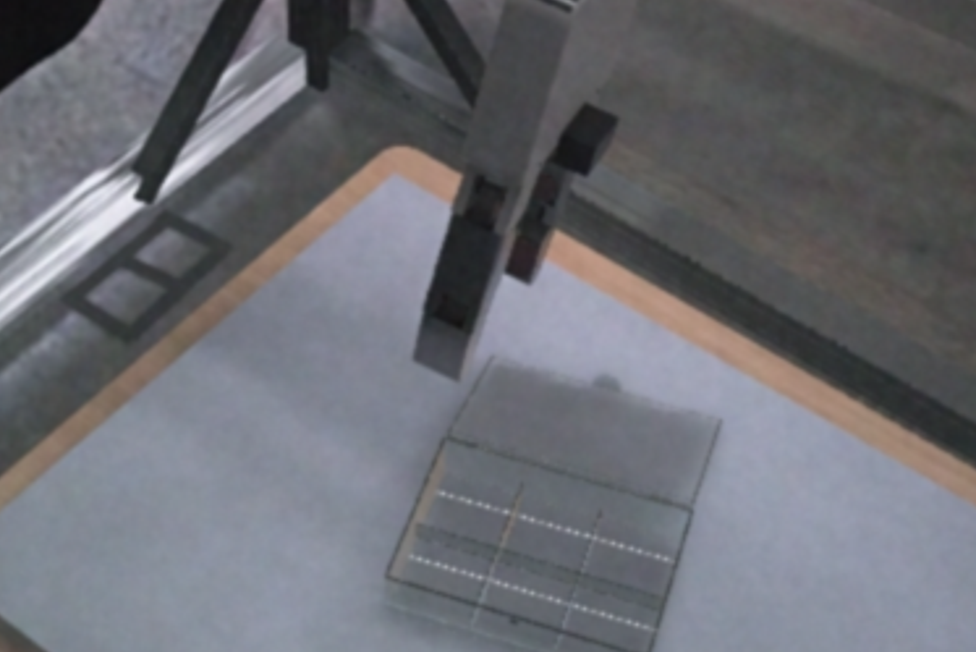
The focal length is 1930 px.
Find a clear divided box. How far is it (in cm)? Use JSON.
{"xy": [545, 595], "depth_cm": 130.4}
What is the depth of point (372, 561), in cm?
132.2
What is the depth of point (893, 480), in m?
1.38
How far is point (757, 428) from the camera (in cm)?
140.4
